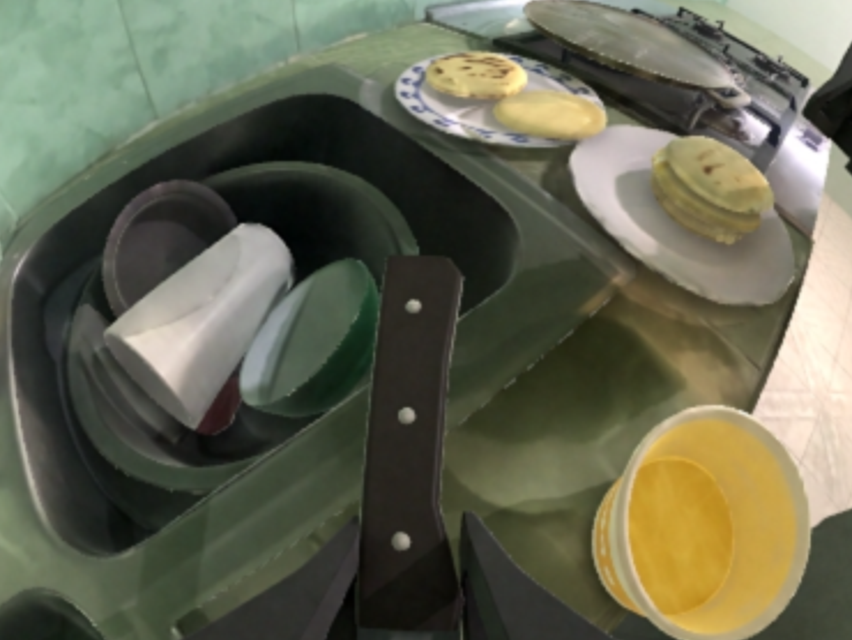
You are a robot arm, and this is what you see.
I can touch the yellow flatbread at pixel x=710, y=233 with my fingertips by moving 0.227m to the right, 0.066m up and 0.221m forward.
For a straight-on approach to the white plate at pixel x=625, y=217, shift the end effector 0.149m to the right and 0.072m up.
The white plate at pixel x=625, y=217 is at a depth of 0.302m.
To be in line with the white container at pixel x=194, y=357, the fingertips should slide 0.184m to the left.
